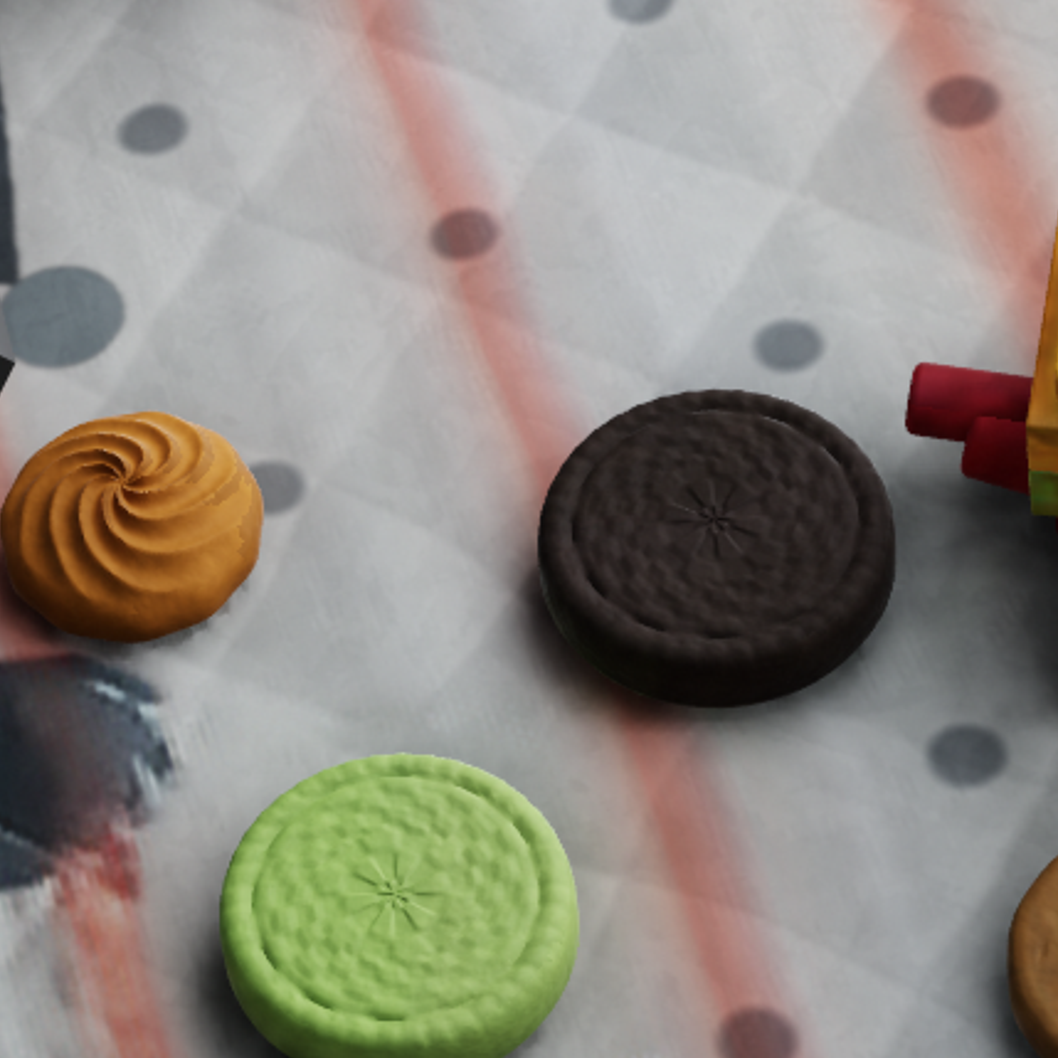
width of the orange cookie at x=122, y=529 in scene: 3 cm
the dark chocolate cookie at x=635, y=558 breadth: 4 cm
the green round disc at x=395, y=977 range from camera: 55 cm
